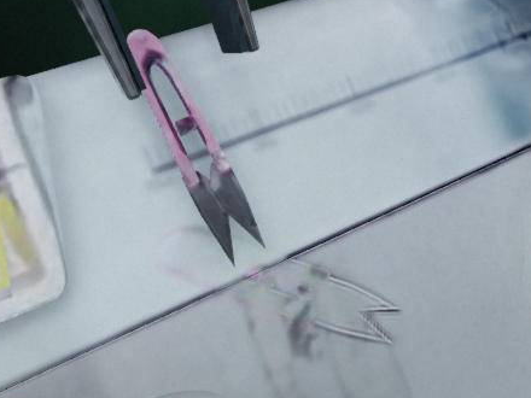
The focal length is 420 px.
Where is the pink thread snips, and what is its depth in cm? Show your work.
Location: (227, 195)
Edge pixels: (131, 31), (229, 216)
Size in pixels = √((229 − 131)² + (216 − 31)²) = 209 px
True size ≈ 8.8 cm
Depth = focal length × true size ÷ size in pixels = 420 × 8.8 ÷ 209 = 17.7 cm
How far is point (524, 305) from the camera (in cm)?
20.7
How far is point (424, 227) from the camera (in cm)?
20.2
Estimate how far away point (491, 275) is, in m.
0.205
